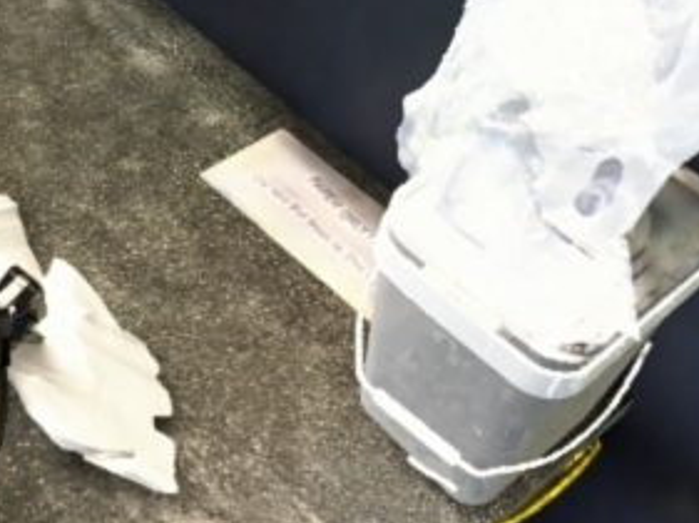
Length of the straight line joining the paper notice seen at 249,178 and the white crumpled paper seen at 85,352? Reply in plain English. Straight line: 33.9 cm.
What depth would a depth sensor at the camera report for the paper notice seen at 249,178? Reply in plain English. Depth: 109.4 cm.
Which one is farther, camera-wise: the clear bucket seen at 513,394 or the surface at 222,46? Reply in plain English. The surface at 222,46 is more distant.
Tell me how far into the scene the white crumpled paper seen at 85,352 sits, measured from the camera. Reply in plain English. It's about 81.5 cm away.
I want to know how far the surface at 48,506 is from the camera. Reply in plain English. 80.5 cm.
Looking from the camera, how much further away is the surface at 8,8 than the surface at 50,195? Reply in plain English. The surface at 8,8 is farther by 18.6 cm.
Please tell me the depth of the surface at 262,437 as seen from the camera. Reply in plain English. The depth is 88.7 cm.
